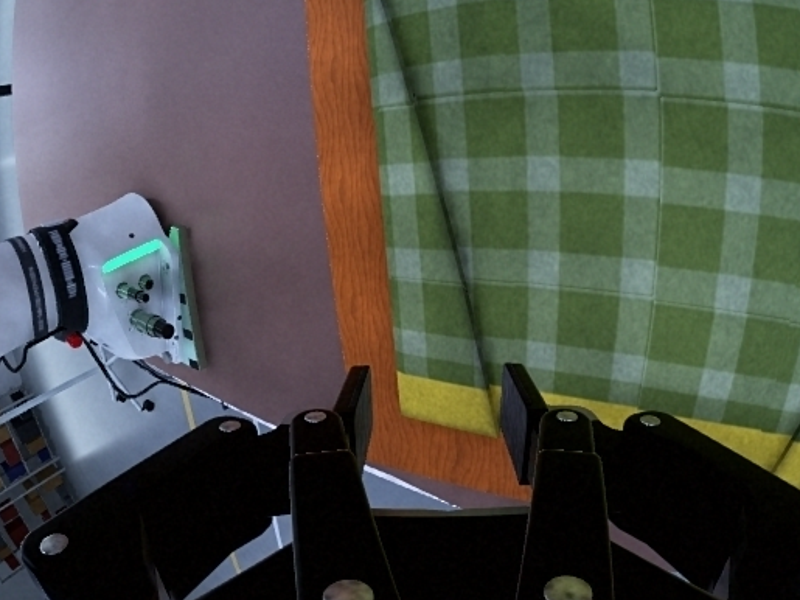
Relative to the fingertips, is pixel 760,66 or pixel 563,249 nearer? pixel 563,249
